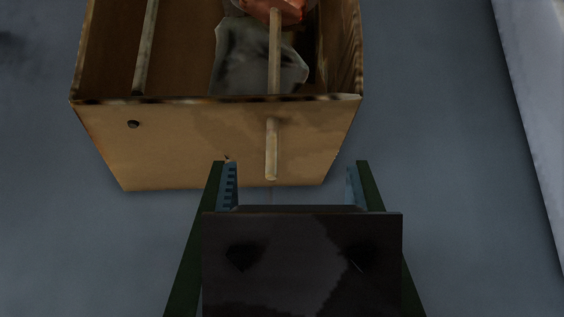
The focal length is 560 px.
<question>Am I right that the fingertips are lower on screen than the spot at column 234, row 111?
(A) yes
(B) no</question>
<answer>(A)</answer>
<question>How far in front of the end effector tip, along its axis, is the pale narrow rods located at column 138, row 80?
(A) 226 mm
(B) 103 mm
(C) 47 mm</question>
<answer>(C)</answer>
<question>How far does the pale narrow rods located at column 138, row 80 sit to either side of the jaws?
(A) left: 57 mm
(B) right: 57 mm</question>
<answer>(A)</answer>
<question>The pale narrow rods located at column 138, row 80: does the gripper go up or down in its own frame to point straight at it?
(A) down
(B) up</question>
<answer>(B)</answer>
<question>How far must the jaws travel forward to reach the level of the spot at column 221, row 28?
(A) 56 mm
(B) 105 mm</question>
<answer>(B)</answer>
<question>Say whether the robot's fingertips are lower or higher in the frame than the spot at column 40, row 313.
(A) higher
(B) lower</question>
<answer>(A)</answer>
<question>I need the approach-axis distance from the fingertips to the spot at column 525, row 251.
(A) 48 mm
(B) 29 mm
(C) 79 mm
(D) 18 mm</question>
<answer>(A)</answer>
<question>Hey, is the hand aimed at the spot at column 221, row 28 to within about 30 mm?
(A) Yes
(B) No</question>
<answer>(B)</answer>
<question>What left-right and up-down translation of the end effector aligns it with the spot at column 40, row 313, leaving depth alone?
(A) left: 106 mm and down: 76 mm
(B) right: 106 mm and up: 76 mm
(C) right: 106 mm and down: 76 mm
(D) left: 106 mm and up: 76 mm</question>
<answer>(A)</answer>
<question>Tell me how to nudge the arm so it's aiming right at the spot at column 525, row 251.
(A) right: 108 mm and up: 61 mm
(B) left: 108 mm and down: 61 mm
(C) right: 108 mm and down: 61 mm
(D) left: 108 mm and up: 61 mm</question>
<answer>(C)</answer>
